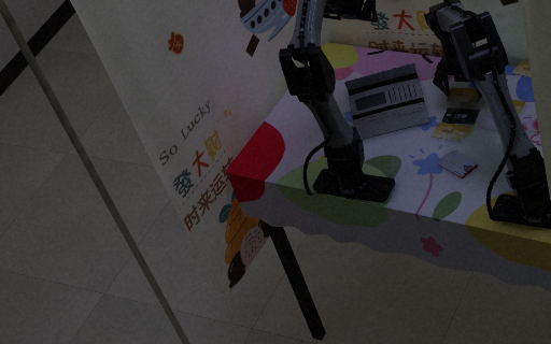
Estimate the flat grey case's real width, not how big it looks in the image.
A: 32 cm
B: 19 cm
B
